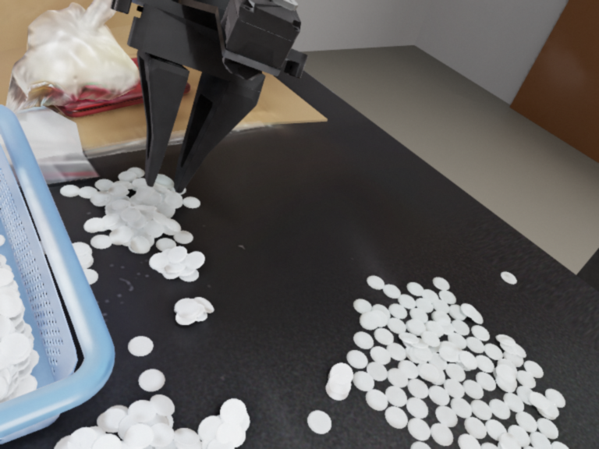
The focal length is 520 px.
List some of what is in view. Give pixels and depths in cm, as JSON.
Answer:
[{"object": "white discs", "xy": [221, 431], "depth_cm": 29.9}, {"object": "blue mesh basket", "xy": [70, 273], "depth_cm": 28.7}, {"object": "disc", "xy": [434, 395], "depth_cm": 36.4}]

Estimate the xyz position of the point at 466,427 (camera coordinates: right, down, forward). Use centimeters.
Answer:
(11.3, 13.8, 35.1)

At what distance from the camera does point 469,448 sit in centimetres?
33.9

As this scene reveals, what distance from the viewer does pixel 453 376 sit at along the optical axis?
1.249 ft

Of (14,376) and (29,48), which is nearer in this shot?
(14,376)

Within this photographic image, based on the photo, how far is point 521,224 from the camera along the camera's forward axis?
6.560 ft

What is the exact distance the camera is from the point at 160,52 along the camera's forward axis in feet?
0.841

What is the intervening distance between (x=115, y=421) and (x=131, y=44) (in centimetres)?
20.5

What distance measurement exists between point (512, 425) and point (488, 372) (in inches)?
1.68

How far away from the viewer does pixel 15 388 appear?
293 mm

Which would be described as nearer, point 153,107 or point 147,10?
point 147,10

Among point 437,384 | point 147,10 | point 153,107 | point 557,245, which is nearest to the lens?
point 147,10

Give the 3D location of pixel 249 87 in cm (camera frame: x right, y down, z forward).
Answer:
(-2.7, -7.4, 27.8)

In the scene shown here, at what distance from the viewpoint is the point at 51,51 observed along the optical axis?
18.66 inches

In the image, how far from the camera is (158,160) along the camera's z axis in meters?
0.295

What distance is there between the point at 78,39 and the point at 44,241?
26.6cm

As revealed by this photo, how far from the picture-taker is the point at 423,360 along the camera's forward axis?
0.382 metres

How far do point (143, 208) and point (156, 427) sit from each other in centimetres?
19.0
